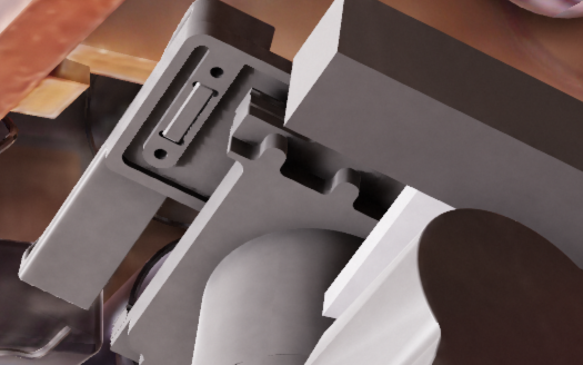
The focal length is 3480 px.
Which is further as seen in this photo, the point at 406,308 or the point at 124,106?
the point at 124,106

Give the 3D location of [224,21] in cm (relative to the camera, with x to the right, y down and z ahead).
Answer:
(-1.6, -3.9, 83.9)

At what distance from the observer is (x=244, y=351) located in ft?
2.67

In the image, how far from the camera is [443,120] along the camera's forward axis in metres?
0.78

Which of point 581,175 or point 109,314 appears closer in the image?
point 581,175

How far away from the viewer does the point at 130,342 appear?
0.87 meters

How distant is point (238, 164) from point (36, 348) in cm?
51.1

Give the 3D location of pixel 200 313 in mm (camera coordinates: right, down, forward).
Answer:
(-22, 32, 855)

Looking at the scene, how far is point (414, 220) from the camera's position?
0.80 meters

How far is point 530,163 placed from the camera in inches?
30.85

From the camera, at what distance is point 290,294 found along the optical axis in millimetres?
825

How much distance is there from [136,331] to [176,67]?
73 millimetres

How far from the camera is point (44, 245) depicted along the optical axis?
0.89 meters

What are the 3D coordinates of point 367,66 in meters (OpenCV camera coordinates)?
(0.017, -0.026, 0.770)

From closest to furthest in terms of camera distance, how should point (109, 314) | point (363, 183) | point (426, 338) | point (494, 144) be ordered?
1. point (426, 338)
2. point (494, 144)
3. point (363, 183)
4. point (109, 314)

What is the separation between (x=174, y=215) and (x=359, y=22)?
2.571 ft

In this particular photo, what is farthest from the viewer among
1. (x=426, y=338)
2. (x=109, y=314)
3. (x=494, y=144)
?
(x=109, y=314)

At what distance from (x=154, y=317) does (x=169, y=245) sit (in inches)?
22.76

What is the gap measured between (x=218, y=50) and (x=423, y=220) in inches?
2.82

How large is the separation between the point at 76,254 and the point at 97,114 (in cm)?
67.2

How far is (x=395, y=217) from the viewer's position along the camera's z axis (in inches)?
31.46

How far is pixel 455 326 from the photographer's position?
73.0 cm

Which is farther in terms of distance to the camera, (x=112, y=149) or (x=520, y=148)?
(x=112, y=149)
